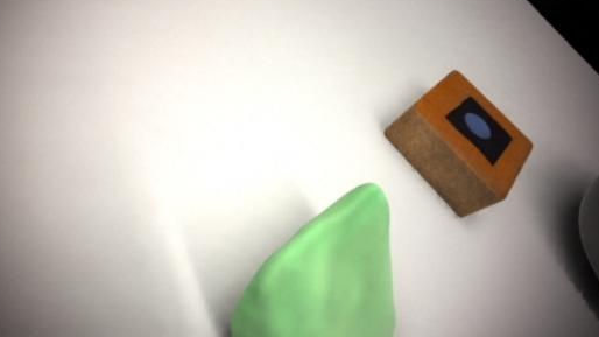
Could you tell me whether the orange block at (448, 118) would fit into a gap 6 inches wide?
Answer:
Yes
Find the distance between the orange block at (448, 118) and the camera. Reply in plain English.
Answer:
Along the camera's viewing axis, the orange block at (448, 118) is 26.2 centimetres out.
